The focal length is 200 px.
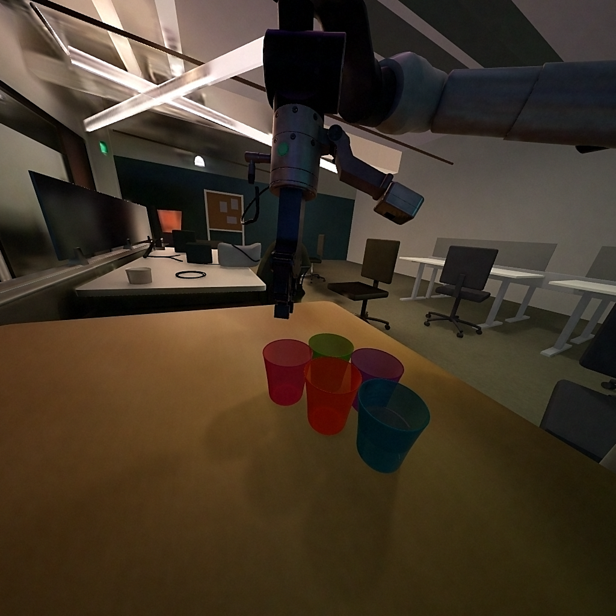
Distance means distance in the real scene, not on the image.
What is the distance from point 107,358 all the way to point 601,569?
668 millimetres

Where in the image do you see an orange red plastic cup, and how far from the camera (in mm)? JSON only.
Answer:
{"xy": [326, 380], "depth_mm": 304}

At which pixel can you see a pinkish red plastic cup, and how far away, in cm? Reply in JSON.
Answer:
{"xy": [287, 368], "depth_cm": 26.8}

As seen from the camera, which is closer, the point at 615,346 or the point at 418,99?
the point at 418,99

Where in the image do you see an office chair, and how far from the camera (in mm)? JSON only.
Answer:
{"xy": [349, 292], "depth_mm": 1985}

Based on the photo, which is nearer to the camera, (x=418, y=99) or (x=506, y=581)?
(x=506, y=581)

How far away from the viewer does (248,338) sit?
1.590 feet

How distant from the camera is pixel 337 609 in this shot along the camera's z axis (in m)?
0.143

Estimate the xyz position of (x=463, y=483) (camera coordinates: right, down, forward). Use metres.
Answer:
(0.173, 0.196, 0.225)

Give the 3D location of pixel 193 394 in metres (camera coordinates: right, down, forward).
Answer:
(-0.177, 0.134, 0.312)

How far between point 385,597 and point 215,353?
38.6 cm

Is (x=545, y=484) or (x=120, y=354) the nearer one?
(x=545, y=484)

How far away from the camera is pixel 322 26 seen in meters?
0.228

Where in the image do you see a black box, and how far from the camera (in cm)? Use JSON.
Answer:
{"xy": [199, 255], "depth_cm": 136.5}

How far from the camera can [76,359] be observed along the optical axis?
0.367 metres

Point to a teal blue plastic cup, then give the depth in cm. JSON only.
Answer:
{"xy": [390, 433], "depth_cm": 19.5}

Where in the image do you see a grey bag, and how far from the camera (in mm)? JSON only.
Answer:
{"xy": [240, 258], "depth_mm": 1309}

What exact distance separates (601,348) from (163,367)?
1465 mm

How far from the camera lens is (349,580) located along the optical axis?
0.155 meters

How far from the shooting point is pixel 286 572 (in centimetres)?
15.6

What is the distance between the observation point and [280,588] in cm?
14.9

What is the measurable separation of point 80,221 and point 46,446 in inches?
45.48

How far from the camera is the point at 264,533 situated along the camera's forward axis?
0.575ft
